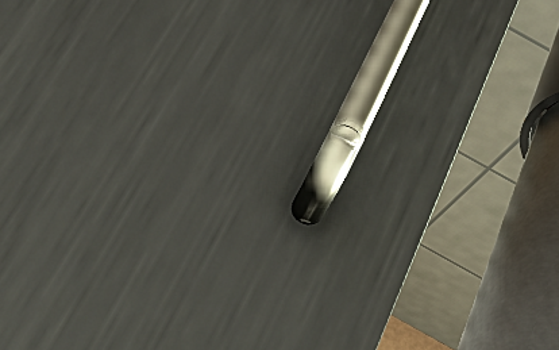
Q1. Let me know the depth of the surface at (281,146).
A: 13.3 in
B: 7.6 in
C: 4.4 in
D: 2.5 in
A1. A

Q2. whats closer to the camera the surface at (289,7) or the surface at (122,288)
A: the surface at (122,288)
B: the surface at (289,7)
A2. A

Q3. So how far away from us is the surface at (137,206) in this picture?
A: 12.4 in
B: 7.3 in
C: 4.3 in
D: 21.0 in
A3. A

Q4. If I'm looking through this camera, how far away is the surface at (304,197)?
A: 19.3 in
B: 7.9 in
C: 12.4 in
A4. C

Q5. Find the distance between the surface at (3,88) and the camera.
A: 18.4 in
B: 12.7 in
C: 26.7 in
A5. B

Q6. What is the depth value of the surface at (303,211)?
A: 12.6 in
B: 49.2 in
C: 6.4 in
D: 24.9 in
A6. A

